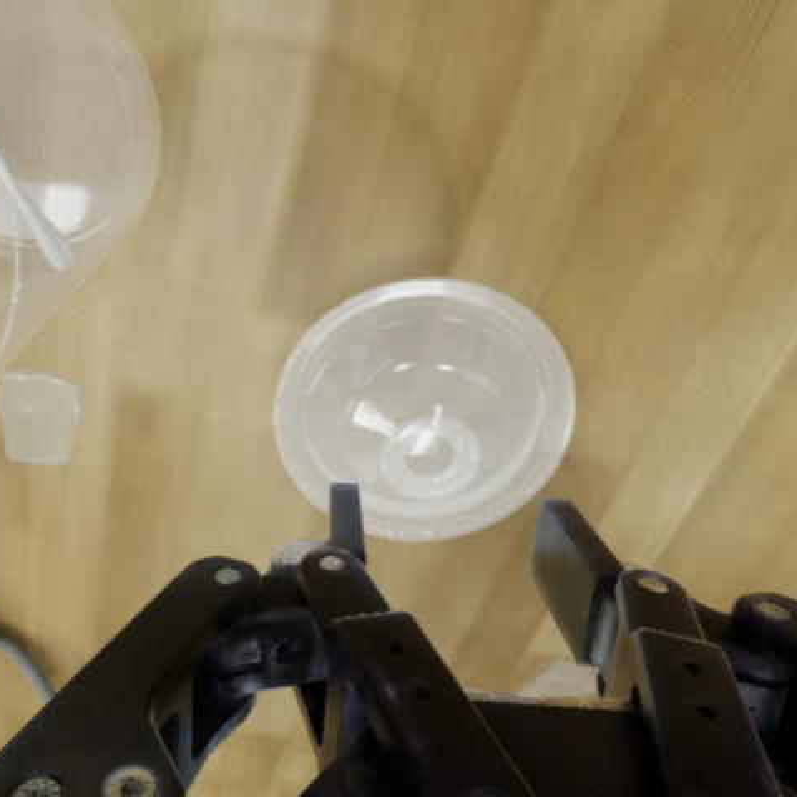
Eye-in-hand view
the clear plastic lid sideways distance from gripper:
left: 0.004 m
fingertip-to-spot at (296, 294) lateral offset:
left: 0.040 m
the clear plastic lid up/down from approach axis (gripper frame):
up: 0.026 m
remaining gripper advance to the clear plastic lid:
0.026 m
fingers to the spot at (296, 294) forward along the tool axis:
0.045 m
